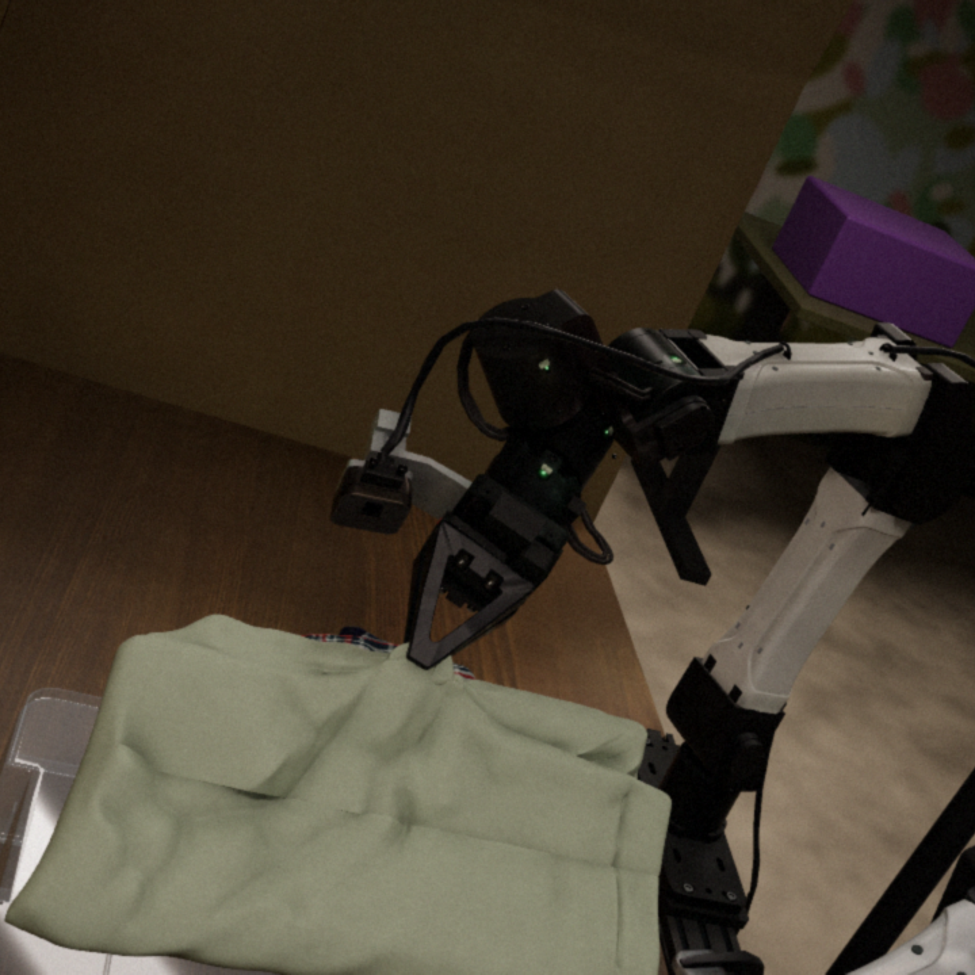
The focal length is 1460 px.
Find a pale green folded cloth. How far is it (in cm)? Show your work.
Pixel: (415, 791)
Opposite edges: (75, 774), (664, 844)
Apparent size = √((664 - 75)² + (844 - 774)²) = 593 px
Physical size ≈ 33.2 cm
Distance from the camera = focal length × physical size / apparent size = 1460 × 33.2 / 593 = 81.7 cm
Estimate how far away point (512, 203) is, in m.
1.529
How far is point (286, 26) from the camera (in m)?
1.399
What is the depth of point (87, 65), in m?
1.382
